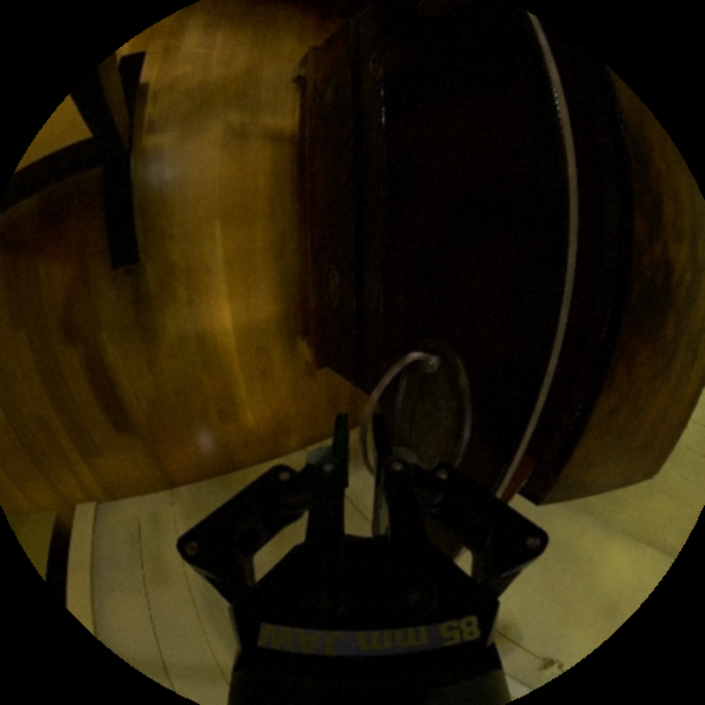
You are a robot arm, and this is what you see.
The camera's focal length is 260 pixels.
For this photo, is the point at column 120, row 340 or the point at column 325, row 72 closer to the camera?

the point at column 325, row 72

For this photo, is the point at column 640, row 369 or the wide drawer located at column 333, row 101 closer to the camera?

the point at column 640, row 369

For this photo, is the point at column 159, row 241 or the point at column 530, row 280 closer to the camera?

the point at column 530, row 280

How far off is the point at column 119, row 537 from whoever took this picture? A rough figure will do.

19 in

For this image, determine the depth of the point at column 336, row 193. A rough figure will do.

20 in

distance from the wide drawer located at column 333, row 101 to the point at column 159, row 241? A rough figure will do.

22 in

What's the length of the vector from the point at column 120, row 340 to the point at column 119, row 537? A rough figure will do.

26 in

